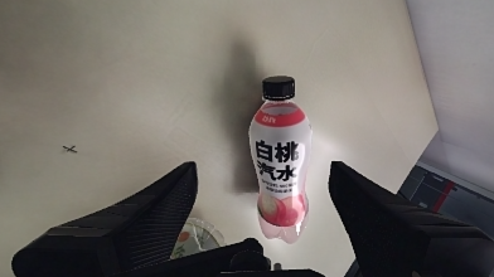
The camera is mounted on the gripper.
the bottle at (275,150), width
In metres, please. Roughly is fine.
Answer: Approximately 0.05 meters
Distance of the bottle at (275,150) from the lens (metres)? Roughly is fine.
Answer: Approximately 0.18 meters
